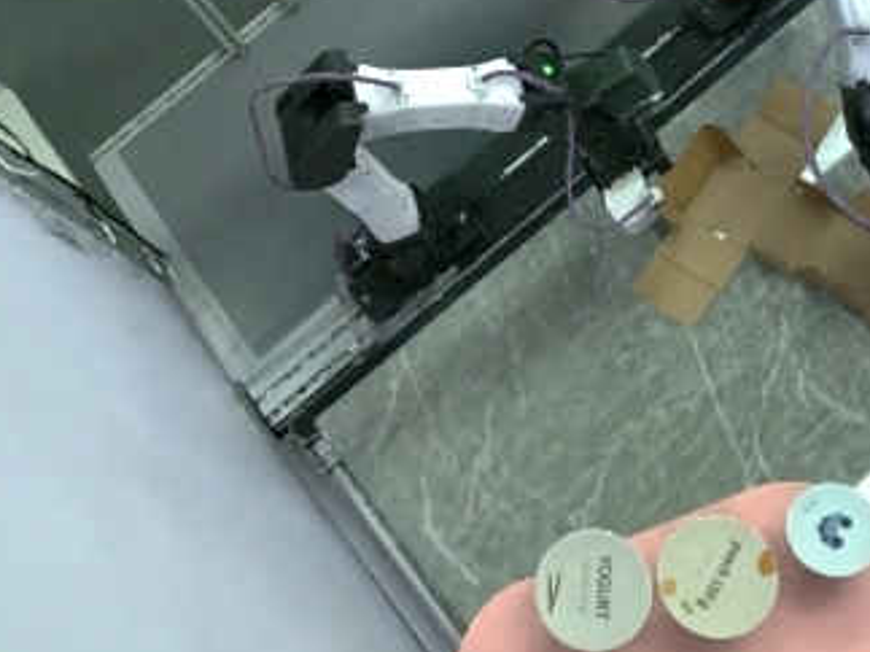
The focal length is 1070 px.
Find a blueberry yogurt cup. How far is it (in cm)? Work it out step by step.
Location: (825, 537)
Edges: (833, 482), (833, 576)
Span in pixels = 576 - 482 = 94 px
True span: about 7.3 cm
Depth = focal length * true span / span in pixels = 1070 * 7.3 / 94 = 83.1 cm
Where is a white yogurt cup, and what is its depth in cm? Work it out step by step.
Location: (588, 610)
Edges: (536, 590), (651, 590)
Span in pixels = 651 - 536 = 115 px
True span: about 9.4 cm
Depth = focal length * true span / span in pixels = 1070 * 9.4 / 115 = 87.5 cm
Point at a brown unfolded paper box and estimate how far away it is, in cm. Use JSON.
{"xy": [863, 262], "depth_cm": 133.6}
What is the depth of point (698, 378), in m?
1.337
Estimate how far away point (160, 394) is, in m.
1.196
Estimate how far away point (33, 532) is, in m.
0.716
